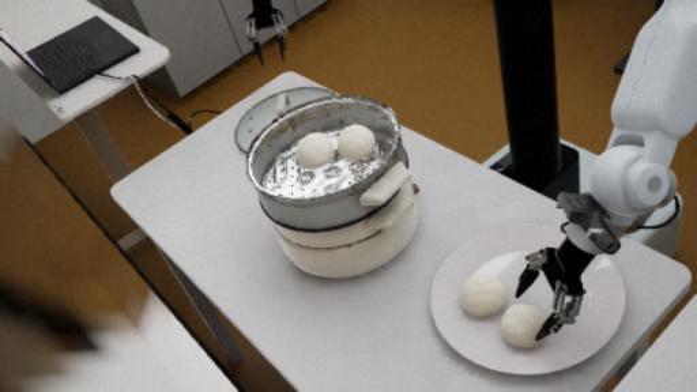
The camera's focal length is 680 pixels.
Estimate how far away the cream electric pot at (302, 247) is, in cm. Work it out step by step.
Physical size ≈ 26.5 cm
Edge pixels: (279, 240), (416, 223)
Size in the image = √((416 − 279)² + (240 − 223)²) = 138 px
Depth = focal length × physical size / size in the image = 680 × 26.5 / 138 = 130.6 cm
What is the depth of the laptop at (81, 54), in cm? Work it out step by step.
Physical size ≈ 29.0 cm
Edge pixels: (25, 62), (138, 46)
Size in the image = √((138 − 25)² + (62 − 46)²) = 114 px
Depth = focal length × physical size / size in the image = 680 × 29.0 / 114 = 173.0 cm
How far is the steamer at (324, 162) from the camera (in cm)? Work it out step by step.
Physical size ≈ 28.5 cm
Edge pixels: (258, 196), (399, 126)
Size in the image = √((399 − 258)² + (196 − 126)²) = 157 px
Depth = focal length × physical size / size in the image = 680 × 28.5 / 157 = 123.4 cm
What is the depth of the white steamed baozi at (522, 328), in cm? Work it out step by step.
Physical size ≈ 6.6 cm
Edge pixels: (522, 304), (522, 347)
Size in the image = 347 − 304 = 43 px
Depth = focal length × physical size / size in the image = 680 × 6.6 / 43 = 104.4 cm
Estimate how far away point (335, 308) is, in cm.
124.9
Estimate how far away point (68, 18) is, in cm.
219.8
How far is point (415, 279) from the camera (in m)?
1.251
